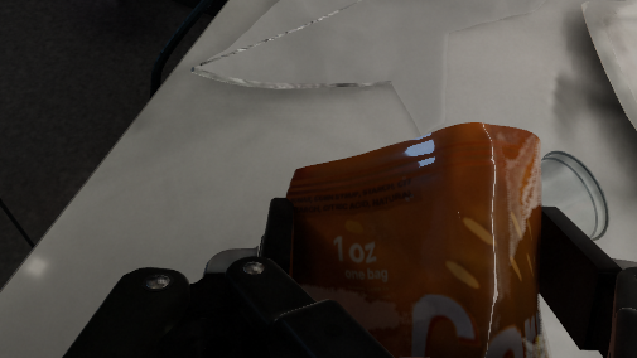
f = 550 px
In the wrist image, what vertical offset does the clear plastic packaging seen at (380, 37) have from the end effector's pointing axis?
Answer:
Up: 3 centimetres
After going 8.7 centimetres forward, am I still short of the clear plastic packaging seen at (380, 37)? Yes or no?
Answer:
Yes
